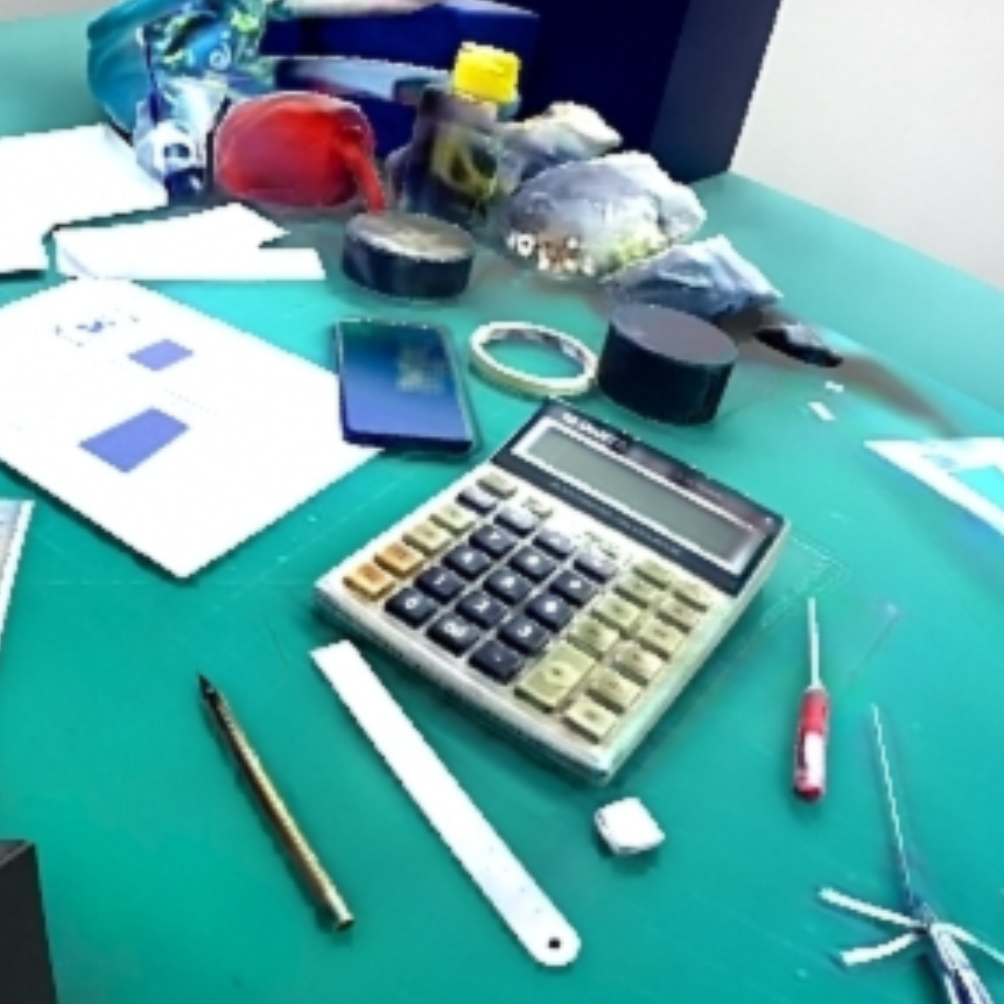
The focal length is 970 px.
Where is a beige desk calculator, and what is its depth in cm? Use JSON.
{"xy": [526, 554], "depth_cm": 46.2}
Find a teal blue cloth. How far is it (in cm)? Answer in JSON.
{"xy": [166, 43], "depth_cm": 83.4}
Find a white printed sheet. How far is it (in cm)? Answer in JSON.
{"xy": [180, 386], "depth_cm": 55.6}
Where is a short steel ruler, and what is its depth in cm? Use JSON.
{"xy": [491, 858], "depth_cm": 34.8}
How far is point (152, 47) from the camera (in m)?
0.840
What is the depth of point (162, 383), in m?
0.555
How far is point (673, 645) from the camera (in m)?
0.434
